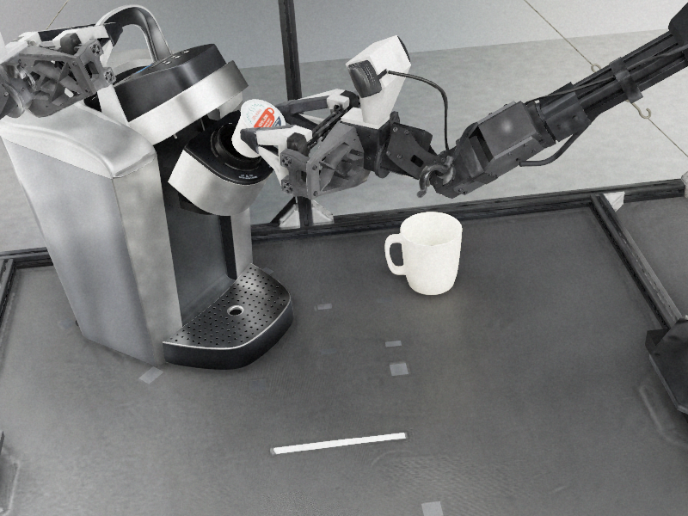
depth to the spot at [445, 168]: 3.0ft.
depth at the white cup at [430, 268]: 4.1ft.
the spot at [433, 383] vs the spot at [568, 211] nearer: The spot at [433, 383].
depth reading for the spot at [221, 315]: 4.0ft.
